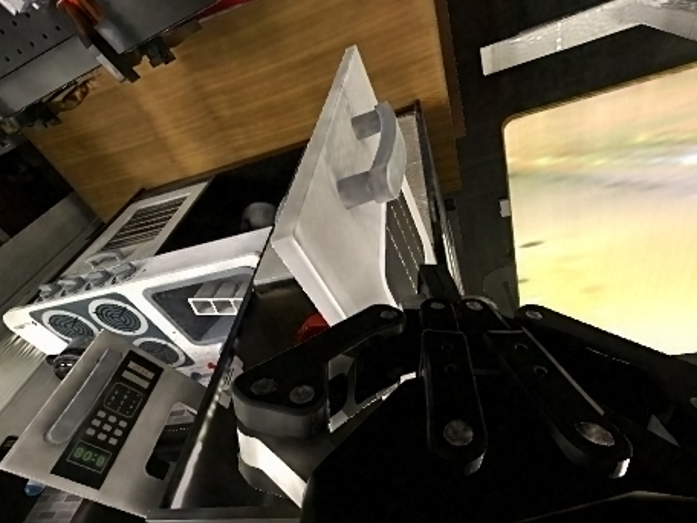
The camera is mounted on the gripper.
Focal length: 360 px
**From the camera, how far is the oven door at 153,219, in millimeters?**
It's about 980 millimetres away.

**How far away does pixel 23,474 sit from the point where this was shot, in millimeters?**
Pixel 23,474 sits about 332 millimetres away.

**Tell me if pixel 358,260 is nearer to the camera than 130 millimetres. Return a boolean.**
false

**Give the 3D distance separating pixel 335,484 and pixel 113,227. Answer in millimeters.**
Roughly 1149 millimetres in a straight line.

